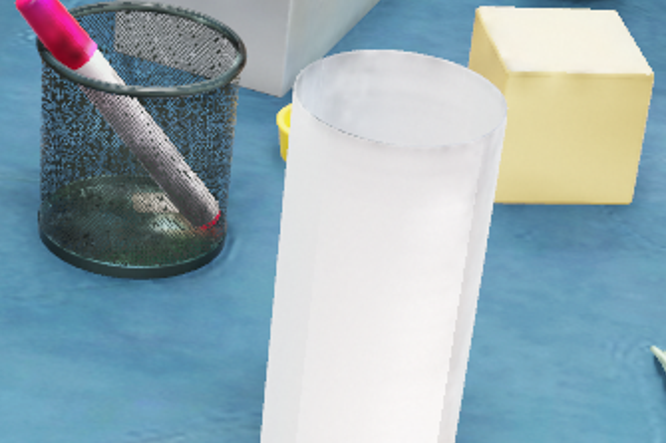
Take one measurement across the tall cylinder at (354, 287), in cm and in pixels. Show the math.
Actual size ≈ 7.3 cm
Endpoints: (276, 280), (476, 299)
Size in pixels = √((476 - 276)² + (299 - 280)²) = 201 px
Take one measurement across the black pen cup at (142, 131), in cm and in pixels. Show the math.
Actual size ≈ 12.6 cm
Endpoints: (142, 2), (142, 280)
Size in pixels = 280 - 2 = 278 px
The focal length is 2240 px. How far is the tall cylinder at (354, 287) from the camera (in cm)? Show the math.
Distance = focal length · actual size / size in pixels = 2240 · 7.3 / 201 = 81.4 cm
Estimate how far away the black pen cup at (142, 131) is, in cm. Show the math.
Distance = focal length · actual size / size in pixels = 2240 · 12.6 / 278 = 101.5 cm
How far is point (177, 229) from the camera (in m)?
1.017
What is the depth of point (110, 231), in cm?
96.7
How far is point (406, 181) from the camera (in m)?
0.763
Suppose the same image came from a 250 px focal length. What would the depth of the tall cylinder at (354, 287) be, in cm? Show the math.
Distance = focal length · actual size / size in pixels = 250 · 7.3 / 201 = 9.1 cm
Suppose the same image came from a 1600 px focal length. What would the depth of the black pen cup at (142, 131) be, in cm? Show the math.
Distance = focal length · actual size / size in pixels = 1600 · 12.6 / 278 = 72.5 cm
